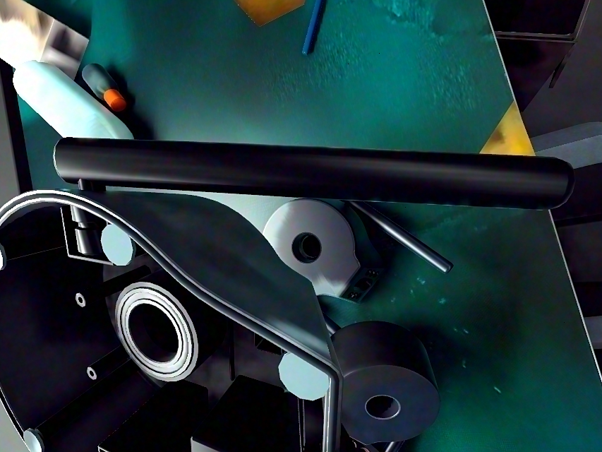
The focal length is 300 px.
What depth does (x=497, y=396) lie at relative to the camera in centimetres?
34.2

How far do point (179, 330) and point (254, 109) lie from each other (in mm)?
372

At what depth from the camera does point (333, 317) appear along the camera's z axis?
39.3 cm

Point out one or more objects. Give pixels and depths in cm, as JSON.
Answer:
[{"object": "pale blue bottle", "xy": [67, 120], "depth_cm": 42.5}, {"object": "small bottle", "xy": [97, 82], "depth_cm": 46.3}, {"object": "blue pen", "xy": [315, 11], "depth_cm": 38.7}, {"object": "small box", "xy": [31, 26], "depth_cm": 47.7}]

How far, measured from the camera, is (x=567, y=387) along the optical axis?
0.325 m

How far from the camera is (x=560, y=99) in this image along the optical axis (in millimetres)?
944

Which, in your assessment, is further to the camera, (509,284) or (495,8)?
(495,8)

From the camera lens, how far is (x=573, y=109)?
36.84 inches

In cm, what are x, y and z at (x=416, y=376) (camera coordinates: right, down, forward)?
(10.5, 13.8, 28.4)

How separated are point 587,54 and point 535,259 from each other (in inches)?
38.67

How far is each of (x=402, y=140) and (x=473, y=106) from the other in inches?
3.08

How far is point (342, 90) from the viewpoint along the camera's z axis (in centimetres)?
38.7

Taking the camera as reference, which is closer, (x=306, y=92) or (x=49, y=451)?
(x=49, y=451)

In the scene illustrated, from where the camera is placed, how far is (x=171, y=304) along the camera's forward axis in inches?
4.50

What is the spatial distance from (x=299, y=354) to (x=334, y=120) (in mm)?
368

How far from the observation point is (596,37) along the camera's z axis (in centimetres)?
92.0

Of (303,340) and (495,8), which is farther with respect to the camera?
(495,8)

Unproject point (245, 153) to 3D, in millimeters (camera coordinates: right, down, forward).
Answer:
(-15, -20, 80)
